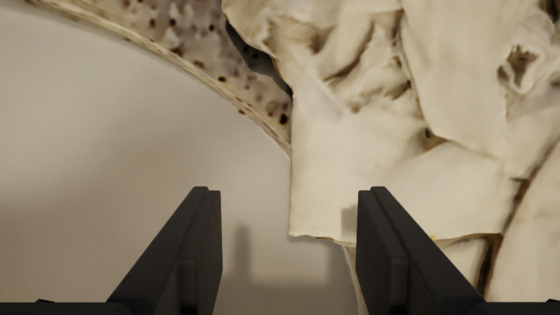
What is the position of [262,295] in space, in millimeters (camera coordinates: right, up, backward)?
(-9, -75, -282)

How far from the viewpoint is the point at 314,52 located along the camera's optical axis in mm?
186

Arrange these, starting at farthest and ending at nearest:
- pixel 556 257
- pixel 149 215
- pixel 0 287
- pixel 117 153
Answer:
pixel 0 287, pixel 149 215, pixel 117 153, pixel 556 257

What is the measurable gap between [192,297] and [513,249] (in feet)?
0.489

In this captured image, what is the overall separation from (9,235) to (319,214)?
23.1 centimetres

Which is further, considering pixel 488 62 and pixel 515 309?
pixel 488 62

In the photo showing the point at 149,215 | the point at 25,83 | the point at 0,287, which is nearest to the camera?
the point at 25,83

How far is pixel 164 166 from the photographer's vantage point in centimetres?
27.9

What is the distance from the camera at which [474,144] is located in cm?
19.1

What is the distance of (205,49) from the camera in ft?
0.624

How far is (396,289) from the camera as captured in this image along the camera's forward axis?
0.094 m

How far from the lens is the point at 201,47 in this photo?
190 millimetres

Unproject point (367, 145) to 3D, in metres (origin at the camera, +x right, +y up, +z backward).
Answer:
(0.031, 0.004, -0.187)

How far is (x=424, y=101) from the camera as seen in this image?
0.195 metres

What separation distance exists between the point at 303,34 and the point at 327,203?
0.059 metres

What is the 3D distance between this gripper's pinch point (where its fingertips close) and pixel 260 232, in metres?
0.137

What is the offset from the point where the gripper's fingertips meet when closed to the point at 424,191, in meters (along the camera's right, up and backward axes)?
(0.049, 0.007, -0.051)

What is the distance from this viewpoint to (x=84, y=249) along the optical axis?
0.324 meters

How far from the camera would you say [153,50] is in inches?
8.05

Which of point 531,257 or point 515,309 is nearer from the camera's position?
point 515,309

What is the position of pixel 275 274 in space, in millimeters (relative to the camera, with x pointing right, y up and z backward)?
(-2, -61, -273)

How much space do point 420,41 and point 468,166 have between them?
49 millimetres

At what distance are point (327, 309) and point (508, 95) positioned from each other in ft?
0.417

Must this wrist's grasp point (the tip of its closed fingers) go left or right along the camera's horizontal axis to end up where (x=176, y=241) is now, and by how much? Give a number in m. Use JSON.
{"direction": "left", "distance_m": 0.022}

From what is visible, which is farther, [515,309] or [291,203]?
[291,203]

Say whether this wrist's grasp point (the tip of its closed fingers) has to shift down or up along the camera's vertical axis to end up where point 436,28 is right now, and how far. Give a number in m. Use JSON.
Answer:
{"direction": "up", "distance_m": 0.065}
